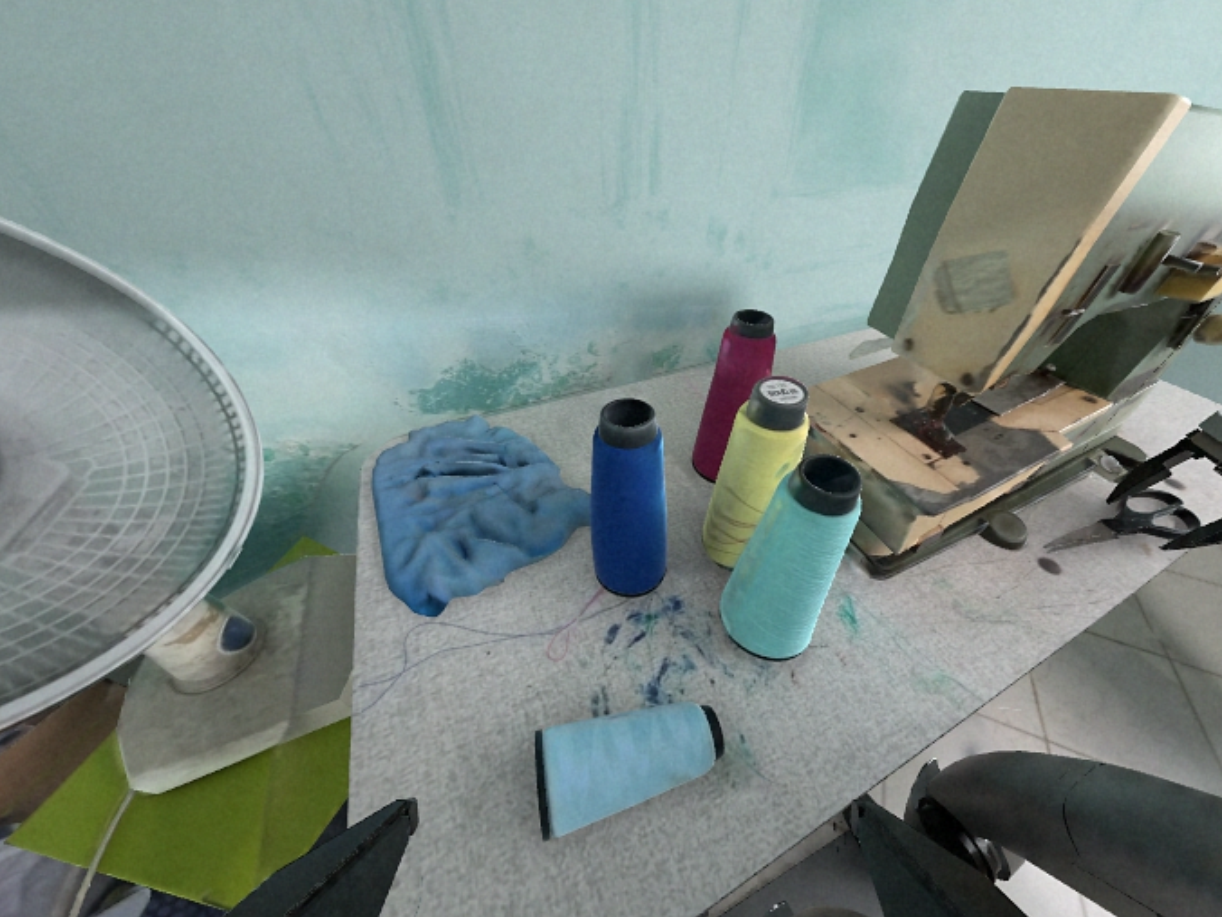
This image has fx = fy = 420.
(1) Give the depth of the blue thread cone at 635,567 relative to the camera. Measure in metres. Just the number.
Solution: 0.318
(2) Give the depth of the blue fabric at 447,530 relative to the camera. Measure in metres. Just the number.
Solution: 0.368
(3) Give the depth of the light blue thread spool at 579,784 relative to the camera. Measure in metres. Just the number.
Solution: 0.217
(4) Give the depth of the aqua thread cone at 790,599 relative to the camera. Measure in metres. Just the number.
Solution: 0.258
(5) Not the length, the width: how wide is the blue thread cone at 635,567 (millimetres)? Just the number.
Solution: 53
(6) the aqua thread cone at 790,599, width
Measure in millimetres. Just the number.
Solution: 53
